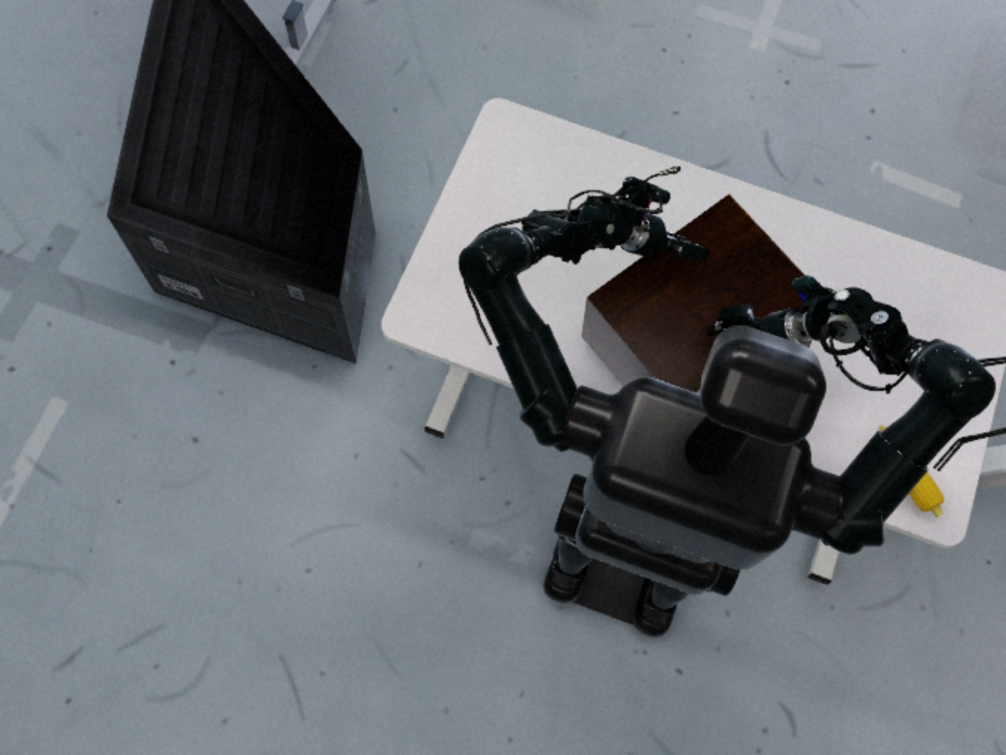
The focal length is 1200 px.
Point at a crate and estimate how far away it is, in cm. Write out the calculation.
Position in the image: (287, 210)
Edge pixels: (129, 108), (363, 158)
Span in the image = √((363 − 129)² + (158 − 108)²) = 239 px
Actual span ≈ 58.1 cm
Distance from the camera = focal length × actual span / span in the image = 1200 × 58.1 / 239 = 291.7 cm
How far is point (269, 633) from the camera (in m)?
2.887
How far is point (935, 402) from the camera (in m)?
1.711
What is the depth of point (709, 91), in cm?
346.7
